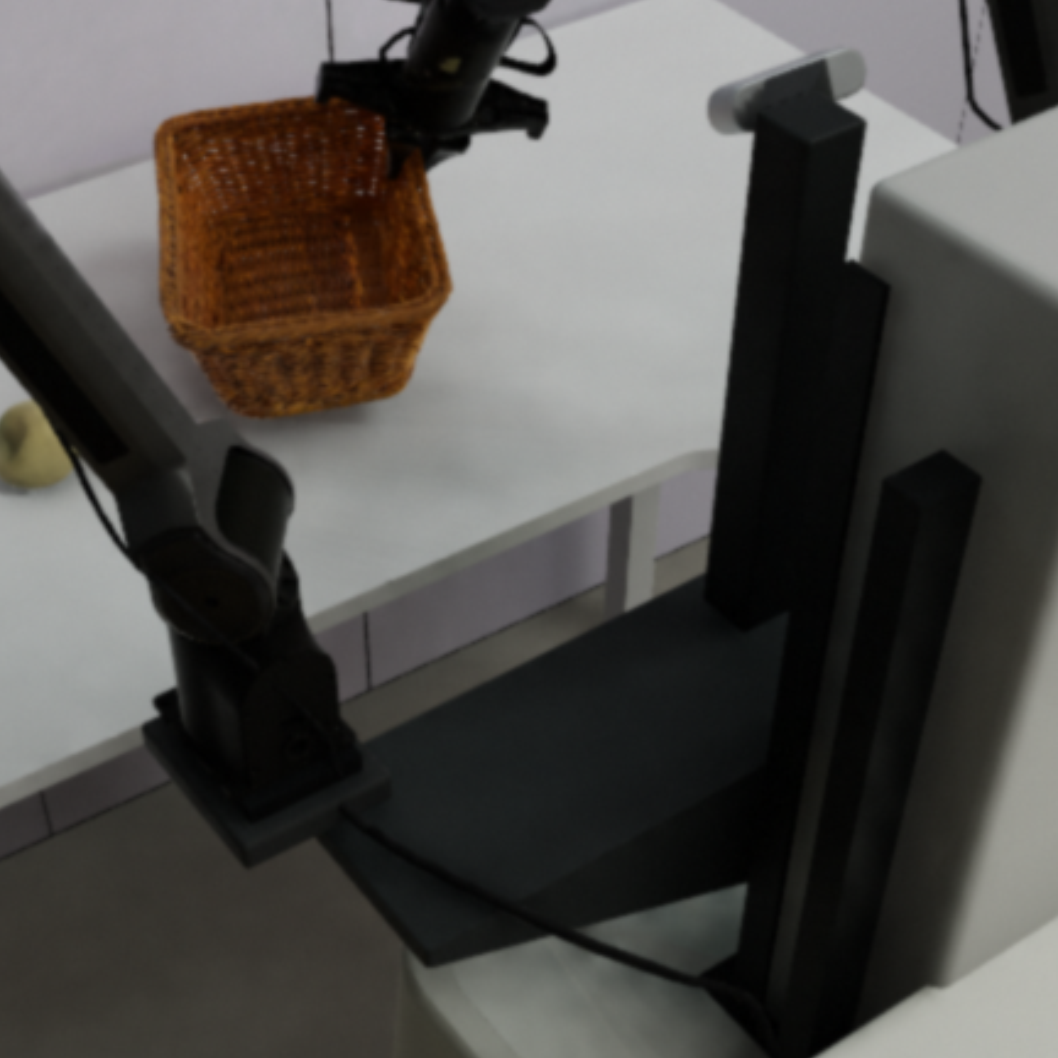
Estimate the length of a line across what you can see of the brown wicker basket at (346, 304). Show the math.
Physical span ~ 19.3 cm
Edge pixels: (159, 274), (440, 236)
Span in the image = sqrt((440 - 159)**2 + (274 - 236)**2) = 284 px
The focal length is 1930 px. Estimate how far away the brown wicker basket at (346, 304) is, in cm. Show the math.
Depth = focal length * physical span / span in the image = 1930 * 19.3 / 284 = 131.2 cm
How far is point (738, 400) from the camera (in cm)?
106.4
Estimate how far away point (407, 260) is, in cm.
136.1
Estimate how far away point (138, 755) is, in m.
2.087
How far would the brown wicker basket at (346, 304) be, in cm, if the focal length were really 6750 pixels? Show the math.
Depth = focal length * physical span / span in the image = 6750 * 19.3 / 284 = 458.7 cm
